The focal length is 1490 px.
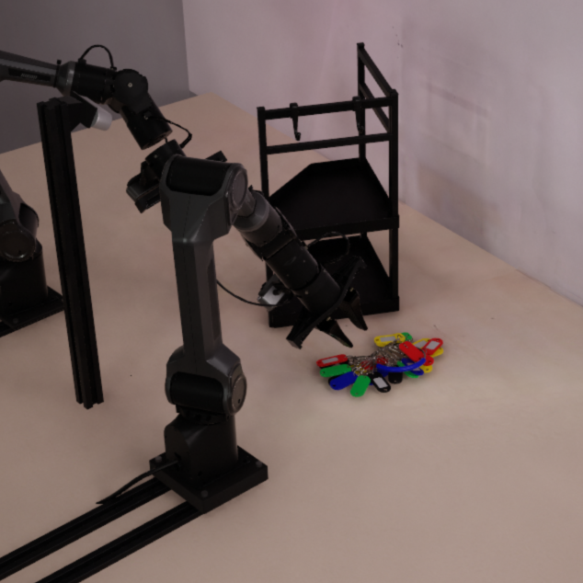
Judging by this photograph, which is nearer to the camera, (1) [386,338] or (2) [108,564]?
(2) [108,564]

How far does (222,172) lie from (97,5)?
1876 millimetres

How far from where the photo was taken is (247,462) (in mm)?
2035

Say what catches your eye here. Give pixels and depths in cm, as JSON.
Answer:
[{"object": "black rack", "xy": [335, 195], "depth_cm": 244.8}]

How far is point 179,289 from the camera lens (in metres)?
1.882

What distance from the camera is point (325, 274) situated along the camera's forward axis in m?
2.152

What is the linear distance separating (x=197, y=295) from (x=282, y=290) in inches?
12.54

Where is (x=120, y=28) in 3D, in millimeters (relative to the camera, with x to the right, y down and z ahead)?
(-406, -621, 3528)

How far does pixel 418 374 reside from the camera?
7.371ft

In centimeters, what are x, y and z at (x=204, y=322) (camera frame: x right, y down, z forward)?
(-11.1, 3.9, 190.2)

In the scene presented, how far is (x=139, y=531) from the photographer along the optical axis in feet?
6.429

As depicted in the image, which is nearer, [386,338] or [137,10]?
[386,338]

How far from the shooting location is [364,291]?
2476 millimetres

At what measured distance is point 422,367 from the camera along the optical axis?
2266 millimetres

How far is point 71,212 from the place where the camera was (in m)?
2.068

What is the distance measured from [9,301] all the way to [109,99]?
1.240 ft

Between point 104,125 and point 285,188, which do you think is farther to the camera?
point 285,188

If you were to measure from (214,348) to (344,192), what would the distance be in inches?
23.59
